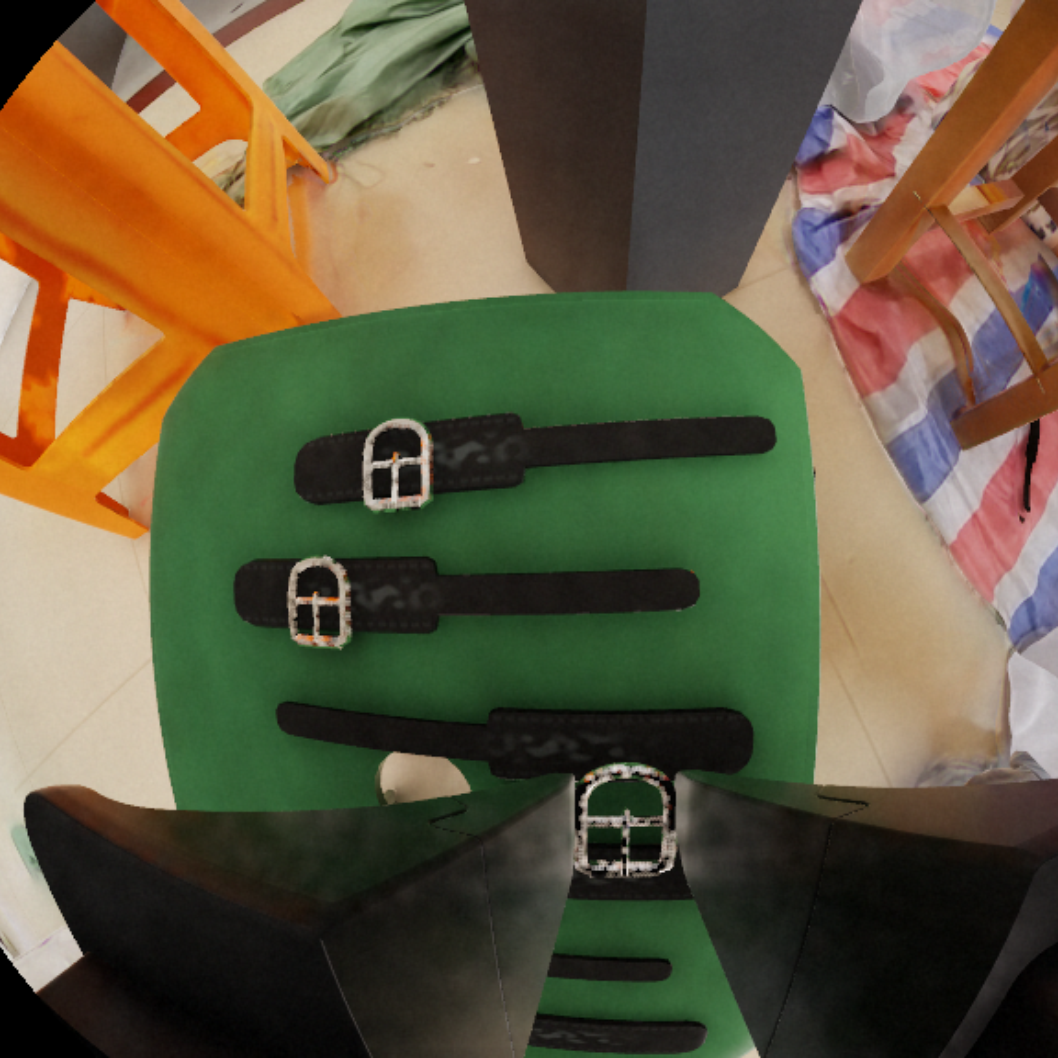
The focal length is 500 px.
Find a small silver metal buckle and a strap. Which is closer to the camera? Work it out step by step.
Small silver metal buckle: pixel (616, 867), depth ~ 7.7 cm
Strap: pixel (478, 460), depth ~ 11.8 cm
Comparison: 7.7 < 11.8
Closer to the camera: small silver metal buckle
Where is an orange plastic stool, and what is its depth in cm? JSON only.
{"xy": [109, 237], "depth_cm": 14.3}
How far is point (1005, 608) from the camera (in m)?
0.379
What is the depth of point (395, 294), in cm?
42.3
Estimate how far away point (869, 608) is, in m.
0.390
